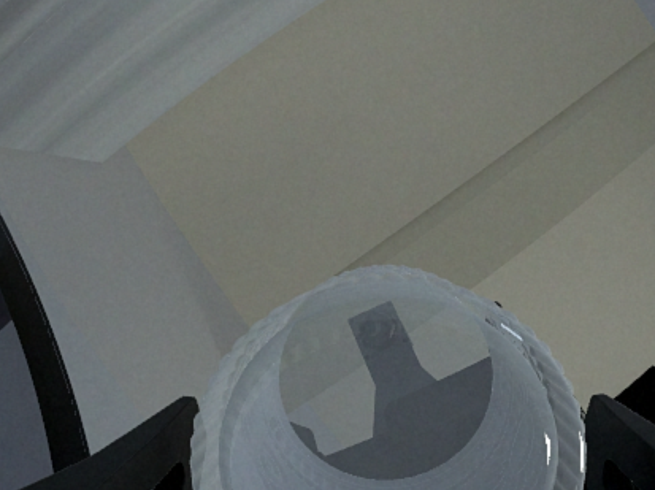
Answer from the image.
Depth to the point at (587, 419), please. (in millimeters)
Maybe 101 mm.
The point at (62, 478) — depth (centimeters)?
6.9 cm or so.
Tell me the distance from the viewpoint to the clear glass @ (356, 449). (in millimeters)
Maybe 82 mm.
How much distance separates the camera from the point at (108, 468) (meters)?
0.074 m from the camera.
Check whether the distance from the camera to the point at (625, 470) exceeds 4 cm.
yes
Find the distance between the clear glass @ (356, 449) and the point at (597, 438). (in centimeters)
Roughly 5.3 cm in a straight line.
